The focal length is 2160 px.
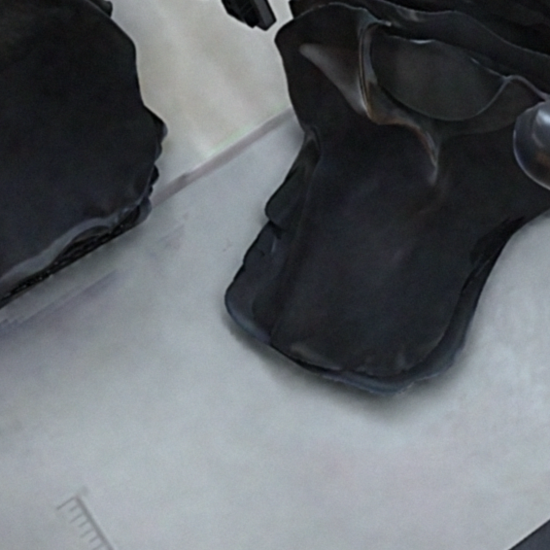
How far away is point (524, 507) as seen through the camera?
101.4 centimetres

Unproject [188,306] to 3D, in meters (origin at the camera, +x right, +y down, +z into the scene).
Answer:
(-0.044, 0.016, 1.103)

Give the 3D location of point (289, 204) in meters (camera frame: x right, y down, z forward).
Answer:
(0.007, -0.036, 1.096)

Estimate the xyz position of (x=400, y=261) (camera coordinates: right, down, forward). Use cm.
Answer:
(6.1, -0.6, 104.9)

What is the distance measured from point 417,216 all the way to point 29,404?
8.66 inches

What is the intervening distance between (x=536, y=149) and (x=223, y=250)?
47.8cm

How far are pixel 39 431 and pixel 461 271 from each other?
226 millimetres

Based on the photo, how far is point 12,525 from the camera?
1.067 metres

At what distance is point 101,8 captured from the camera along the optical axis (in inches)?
47.37

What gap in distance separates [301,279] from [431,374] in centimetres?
8.0

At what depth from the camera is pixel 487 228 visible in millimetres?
1065

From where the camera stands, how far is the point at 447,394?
1.049 m

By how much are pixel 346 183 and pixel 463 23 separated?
101mm

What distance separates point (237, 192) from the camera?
1.128 m

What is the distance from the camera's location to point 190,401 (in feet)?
3.534

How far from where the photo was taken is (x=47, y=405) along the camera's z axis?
1094 mm

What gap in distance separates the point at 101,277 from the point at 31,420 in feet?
0.276

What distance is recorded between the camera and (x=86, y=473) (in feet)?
3.514
